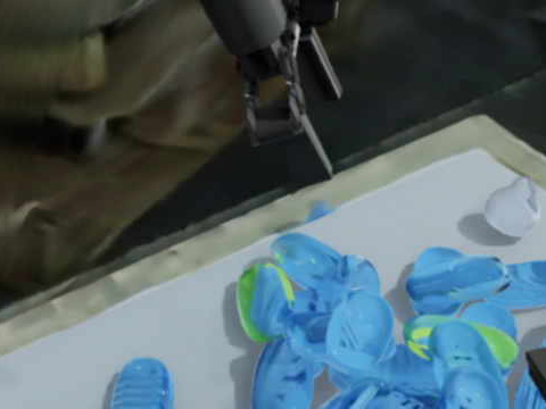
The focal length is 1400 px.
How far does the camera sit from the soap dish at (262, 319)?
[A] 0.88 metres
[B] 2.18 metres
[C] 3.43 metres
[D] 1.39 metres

D

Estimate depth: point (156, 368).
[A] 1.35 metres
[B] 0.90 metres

A

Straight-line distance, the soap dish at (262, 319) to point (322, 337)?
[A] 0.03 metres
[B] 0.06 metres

B

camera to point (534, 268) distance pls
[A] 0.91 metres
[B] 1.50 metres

B

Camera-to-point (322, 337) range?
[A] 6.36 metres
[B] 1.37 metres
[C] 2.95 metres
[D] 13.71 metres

B

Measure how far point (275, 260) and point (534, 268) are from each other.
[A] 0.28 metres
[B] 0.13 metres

A

